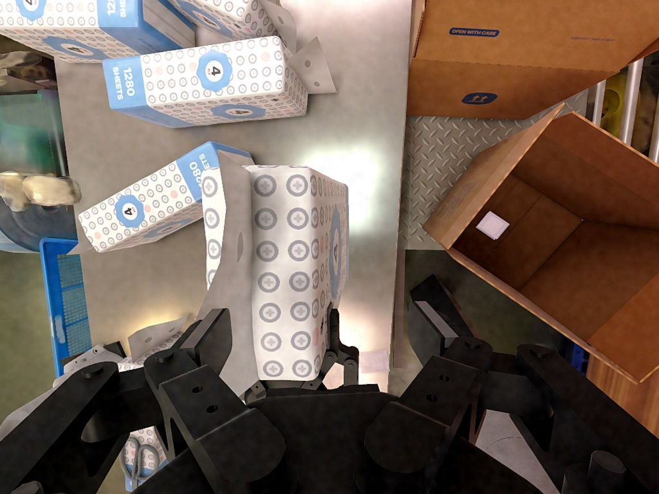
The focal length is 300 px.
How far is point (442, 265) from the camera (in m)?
1.399
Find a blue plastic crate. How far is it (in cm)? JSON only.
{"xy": [54, 291], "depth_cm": 122.3}
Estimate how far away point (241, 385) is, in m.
0.206
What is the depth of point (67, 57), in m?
0.645
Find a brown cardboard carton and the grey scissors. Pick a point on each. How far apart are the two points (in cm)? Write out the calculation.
Brown cardboard carton: at (590, 290), depth ≈ 65.5 cm
Grey scissors: at (132, 475), depth ≈ 65.3 cm
Offset across the image ≈ 107.3 cm
Depth offset = 65.5 - 65.3 = 0.2 cm
Straight-line distance = sqrt(offset across the image^2 + depth offset^2) = sqrt(107.3^2 + 0.2^2) = 107.3 cm
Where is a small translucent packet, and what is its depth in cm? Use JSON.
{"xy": [367, 361], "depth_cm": 68.9}
